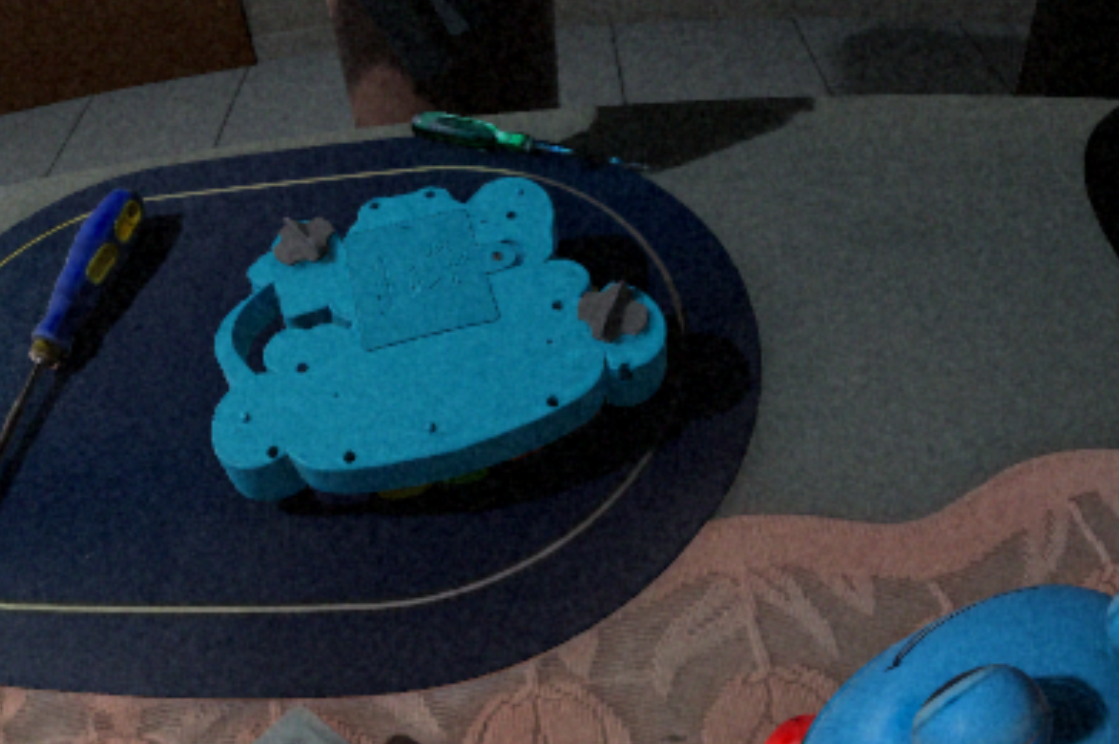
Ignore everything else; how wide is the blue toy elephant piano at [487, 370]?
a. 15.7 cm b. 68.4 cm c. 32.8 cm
a. 15.7 cm
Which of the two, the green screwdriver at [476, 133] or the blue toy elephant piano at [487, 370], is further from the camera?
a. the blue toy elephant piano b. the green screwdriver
b. the green screwdriver
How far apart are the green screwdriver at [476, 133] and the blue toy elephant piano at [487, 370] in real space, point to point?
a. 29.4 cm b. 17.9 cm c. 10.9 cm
b. 17.9 cm
